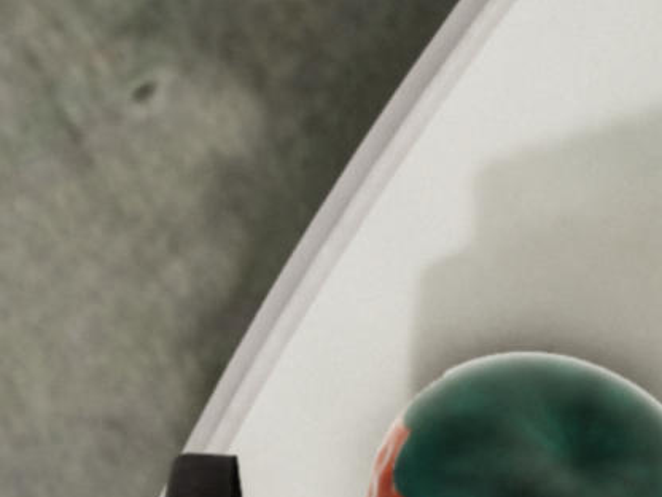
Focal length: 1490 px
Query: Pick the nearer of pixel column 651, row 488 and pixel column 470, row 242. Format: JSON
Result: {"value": "pixel column 651, row 488"}
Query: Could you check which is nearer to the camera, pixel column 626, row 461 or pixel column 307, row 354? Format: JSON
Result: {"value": "pixel column 626, row 461"}
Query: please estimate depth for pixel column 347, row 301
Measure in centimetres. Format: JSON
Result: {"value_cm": 19.9}
